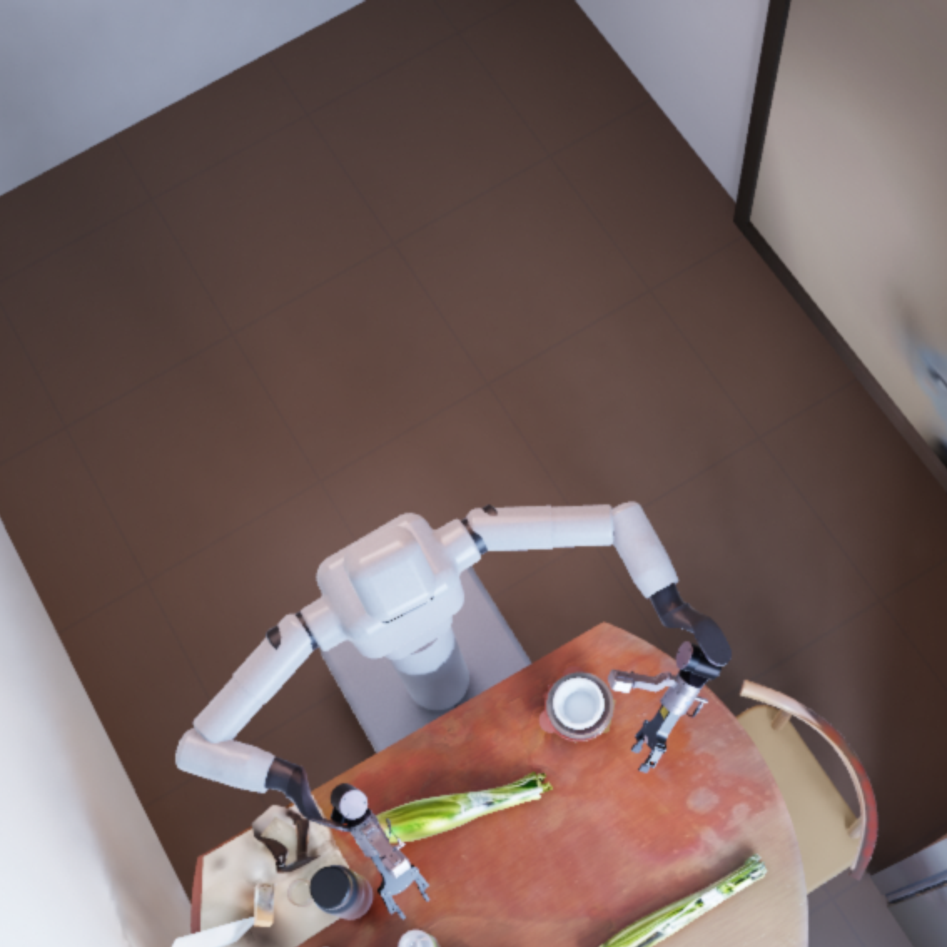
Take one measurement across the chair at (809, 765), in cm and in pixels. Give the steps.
Actual size: about 43.8 cm
Edges: (779, 691), (855, 878)
Size in the image = sqrt((855 - 779)^2 + (878 - 691)^2) = 202 px
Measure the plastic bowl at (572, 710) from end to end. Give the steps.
Actual size: about 11.2 cm
Edges: (552, 703), (602, 703)
Size in the image = 602 - 552 = 50 px
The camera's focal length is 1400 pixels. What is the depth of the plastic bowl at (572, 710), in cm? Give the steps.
Distance = focal length * actual size / size in the image = 1400 * 11.2 / 50 = 313.6 cm
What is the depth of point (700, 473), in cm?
420.6
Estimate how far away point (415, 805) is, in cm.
310.8
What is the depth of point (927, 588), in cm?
402.8
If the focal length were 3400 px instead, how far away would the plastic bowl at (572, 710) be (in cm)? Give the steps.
Distance = focal length * actual size / size in the image = 3400 * 11.2 / 50 = 761.6 cm
